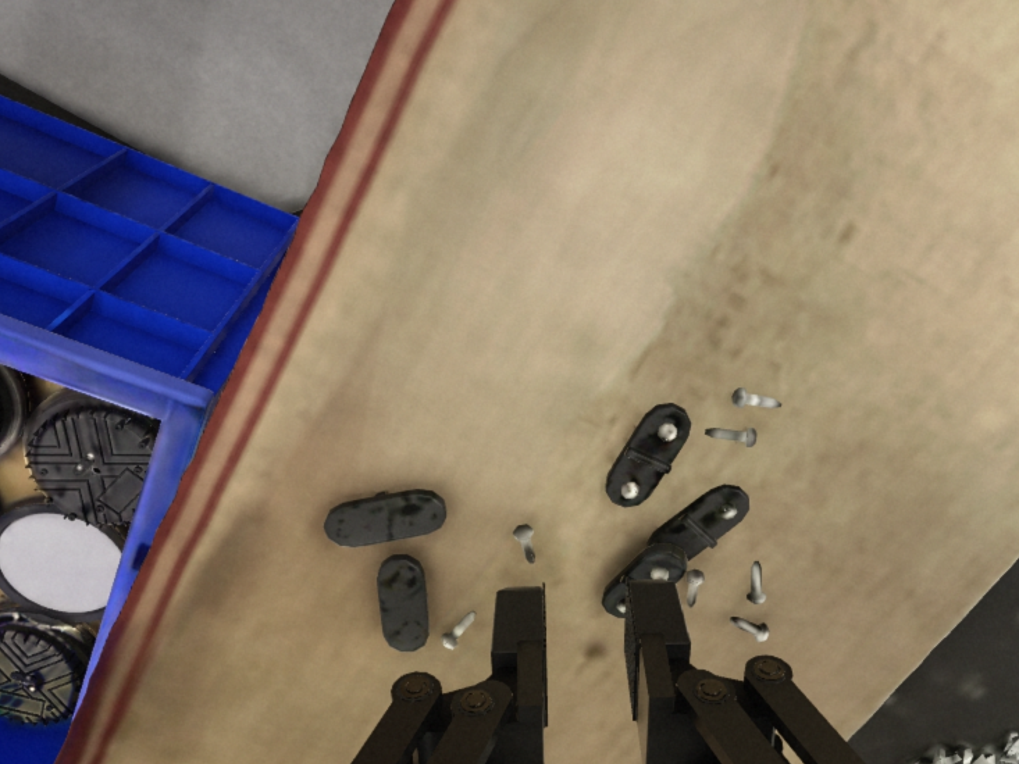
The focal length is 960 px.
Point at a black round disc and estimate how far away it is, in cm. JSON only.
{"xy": [21, 646], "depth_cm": 92.2}
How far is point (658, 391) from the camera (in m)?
0.18
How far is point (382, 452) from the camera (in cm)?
18.3
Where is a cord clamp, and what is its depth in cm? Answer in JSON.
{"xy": [387, 522], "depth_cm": 18.6}
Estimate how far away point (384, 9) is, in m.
0.78
